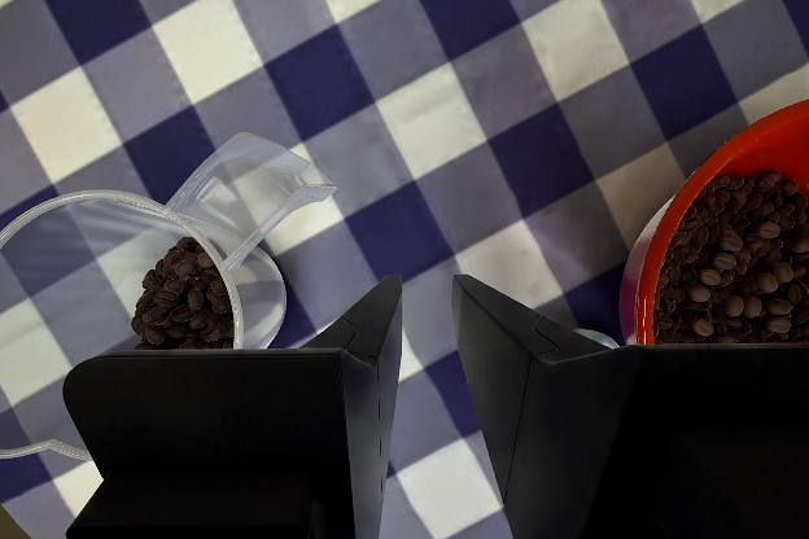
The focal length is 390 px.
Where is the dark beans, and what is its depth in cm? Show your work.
Pixel: (204, 299)
Opposite edges: (192, 274), (205, 325)
Size in pixels = √((205 − 192)² + (325 − 274)²) = 53 px
Actual size ≈ 2.3 cm
Distance = focal length × actual size / size in pixels = 390 × 2.3 / 53 = 16.9 cm
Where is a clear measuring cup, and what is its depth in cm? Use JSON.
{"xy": [96, 250], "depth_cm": 15.0}
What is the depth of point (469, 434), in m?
0.208
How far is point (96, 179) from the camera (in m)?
0.199
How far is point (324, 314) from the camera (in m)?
0.204
